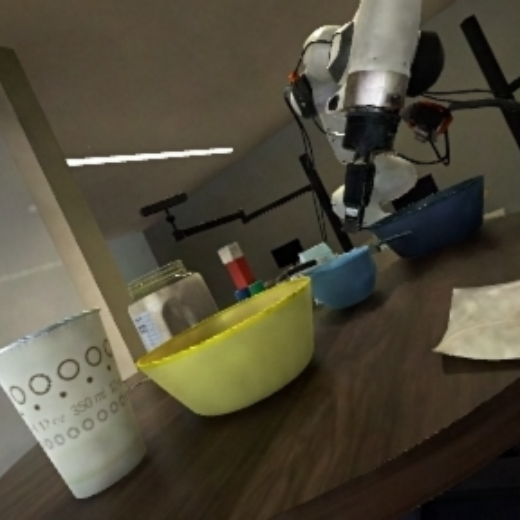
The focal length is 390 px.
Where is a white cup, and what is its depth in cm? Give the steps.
Pixel: (89, 432)
Edge pixels: (38, 330), (114, 481)
Apparent span = √((114 - 38)² + (481 - 330)²) = 169 px
Physical span ≈ 12.4 cm
Depth = focal length · physical span / apparent span = 390 · 12.4 / 169 = 28.6 cm
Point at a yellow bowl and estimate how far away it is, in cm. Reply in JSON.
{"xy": [246, 349], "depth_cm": 27.9}
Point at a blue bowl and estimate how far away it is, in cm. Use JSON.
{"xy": [461, 204], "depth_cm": 51.0}
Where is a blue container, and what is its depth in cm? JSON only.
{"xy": [354, 268], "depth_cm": 44.3}
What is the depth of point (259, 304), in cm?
43.0
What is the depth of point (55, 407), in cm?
27.3
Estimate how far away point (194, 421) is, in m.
0.334
